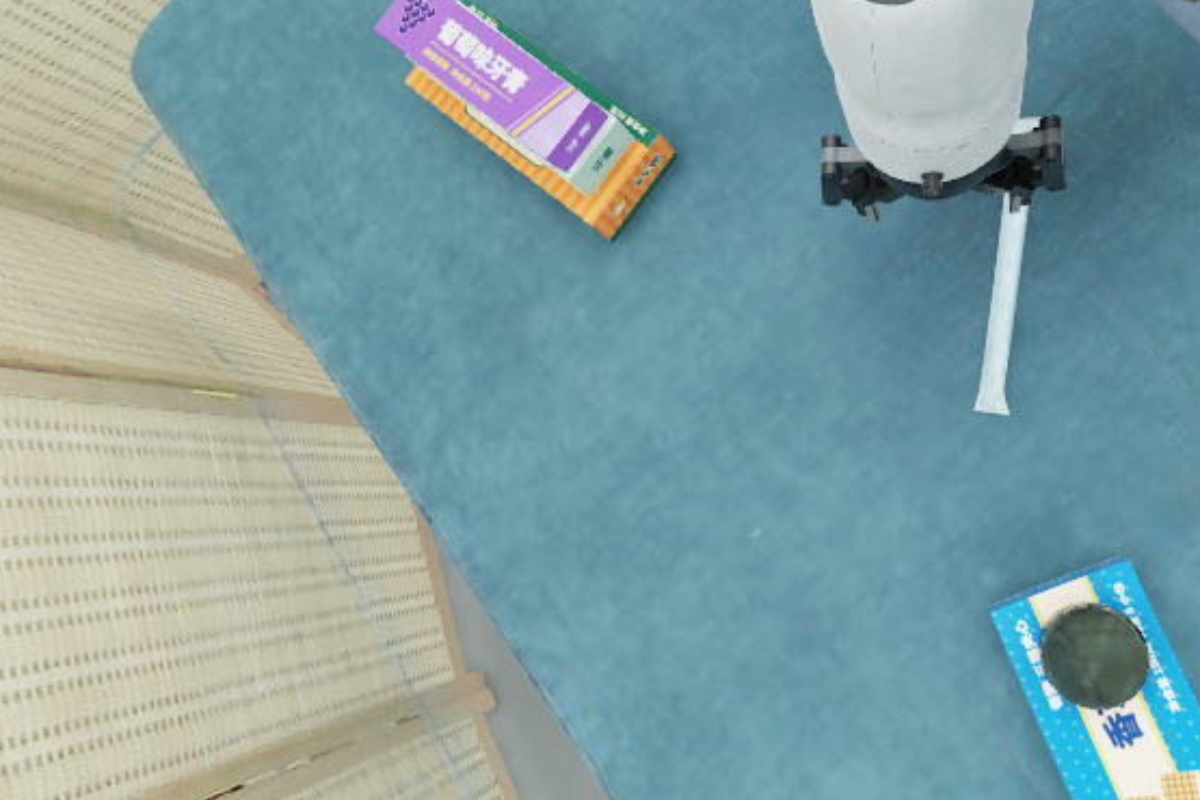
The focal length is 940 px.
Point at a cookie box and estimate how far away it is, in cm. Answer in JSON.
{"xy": [1142, 779], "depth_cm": 58.9}
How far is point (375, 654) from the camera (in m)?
1.367
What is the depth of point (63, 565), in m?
0.961
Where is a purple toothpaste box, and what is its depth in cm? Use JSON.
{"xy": [494, 83], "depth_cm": 67.7}
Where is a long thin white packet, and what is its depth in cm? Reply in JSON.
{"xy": [993, 360], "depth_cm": 68.2}
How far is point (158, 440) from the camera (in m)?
1.133
